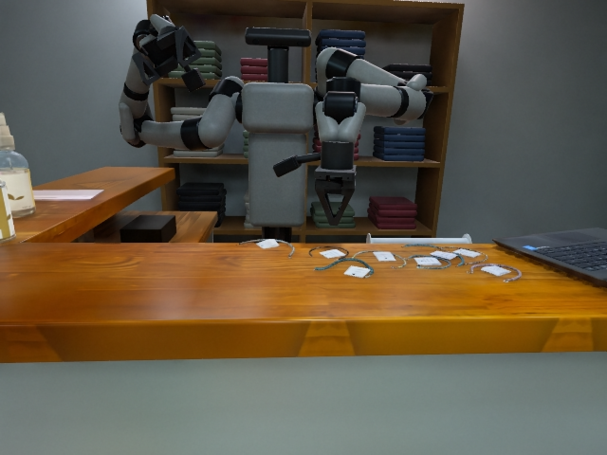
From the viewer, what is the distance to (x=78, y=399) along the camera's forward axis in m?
0.473

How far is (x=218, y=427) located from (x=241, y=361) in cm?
10.3

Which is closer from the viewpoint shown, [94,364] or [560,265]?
[94,364]

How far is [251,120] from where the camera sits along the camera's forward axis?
1.053 meters

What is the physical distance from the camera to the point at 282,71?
1068 mm

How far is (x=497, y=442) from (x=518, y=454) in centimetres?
4.1

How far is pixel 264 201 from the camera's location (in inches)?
45.09

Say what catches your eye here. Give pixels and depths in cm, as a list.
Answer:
- black laptop (574, 259): 62.8 cm

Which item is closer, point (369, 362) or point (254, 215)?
point (369, 362)

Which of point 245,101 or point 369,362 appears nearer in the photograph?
point 369,362

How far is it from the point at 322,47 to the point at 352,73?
56.23 inches

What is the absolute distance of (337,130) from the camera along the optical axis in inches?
25.18

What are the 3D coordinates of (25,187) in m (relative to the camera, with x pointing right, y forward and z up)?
(-0.606, 0.842, 0.088)

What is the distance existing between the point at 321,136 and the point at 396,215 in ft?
6.595

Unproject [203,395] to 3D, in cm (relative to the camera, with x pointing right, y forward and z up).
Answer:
(-12.5, 48.4, -21.1)

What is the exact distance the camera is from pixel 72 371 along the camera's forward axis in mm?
462

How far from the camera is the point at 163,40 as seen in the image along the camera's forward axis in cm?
81.5

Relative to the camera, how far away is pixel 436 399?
50.9 cm
